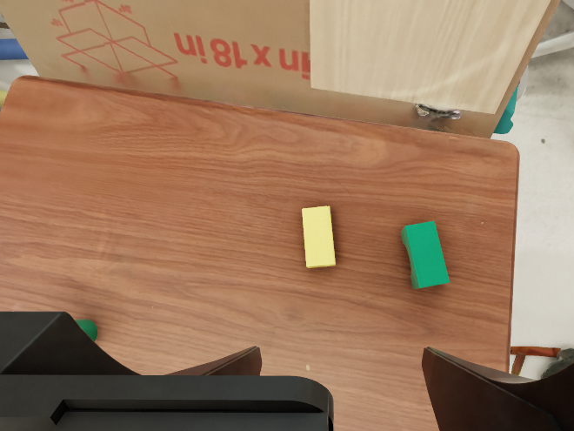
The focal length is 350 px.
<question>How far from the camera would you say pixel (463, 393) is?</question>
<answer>~3.9 inches</answer>
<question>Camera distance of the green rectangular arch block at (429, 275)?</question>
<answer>~12.0 inches</answer>
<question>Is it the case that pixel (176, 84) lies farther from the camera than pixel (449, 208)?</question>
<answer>yes</answer>
